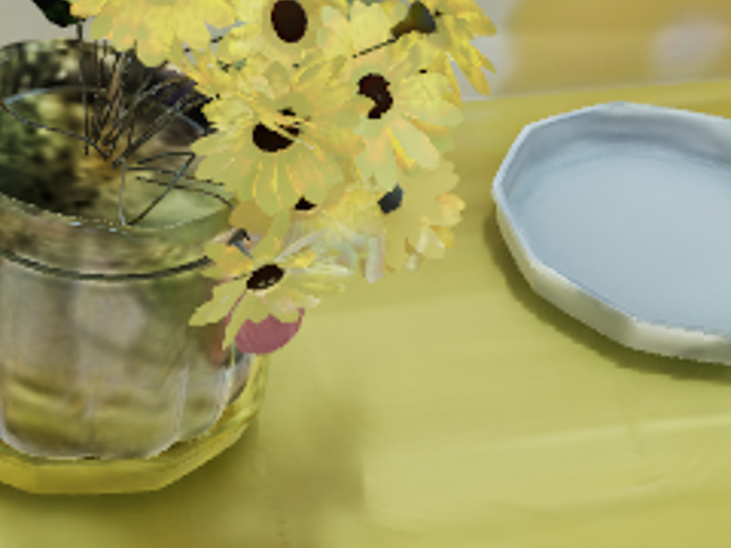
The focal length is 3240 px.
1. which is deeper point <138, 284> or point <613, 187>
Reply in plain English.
That's point <613, 187>.
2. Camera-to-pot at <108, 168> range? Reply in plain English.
Close to 0.796 meters.
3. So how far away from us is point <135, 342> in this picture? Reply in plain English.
Close to 0.784 meters.
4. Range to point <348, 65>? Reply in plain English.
It's roughly 0.715 meters from the lens.
